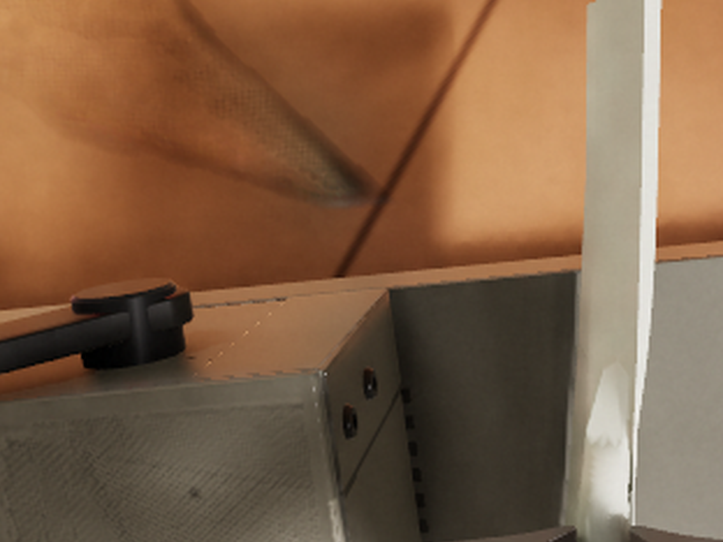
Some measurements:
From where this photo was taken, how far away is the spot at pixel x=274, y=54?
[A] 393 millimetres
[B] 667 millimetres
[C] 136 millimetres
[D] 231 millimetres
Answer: [A] 393 millimetres
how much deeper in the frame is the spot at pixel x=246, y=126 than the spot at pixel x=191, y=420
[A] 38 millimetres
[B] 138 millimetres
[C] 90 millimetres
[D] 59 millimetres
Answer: [B] 138 millimetres
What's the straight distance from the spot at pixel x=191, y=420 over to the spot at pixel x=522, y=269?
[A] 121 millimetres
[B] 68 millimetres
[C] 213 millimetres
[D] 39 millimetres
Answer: [A] 121 millimetres
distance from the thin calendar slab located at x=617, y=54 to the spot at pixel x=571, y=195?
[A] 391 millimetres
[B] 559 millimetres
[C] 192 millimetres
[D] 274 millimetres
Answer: [C] 192 millimetres
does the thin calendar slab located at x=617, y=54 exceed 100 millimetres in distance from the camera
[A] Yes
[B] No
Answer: [A] Yes
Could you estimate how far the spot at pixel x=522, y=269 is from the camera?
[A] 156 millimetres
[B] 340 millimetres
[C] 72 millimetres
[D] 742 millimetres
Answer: [B] 340 millimetres
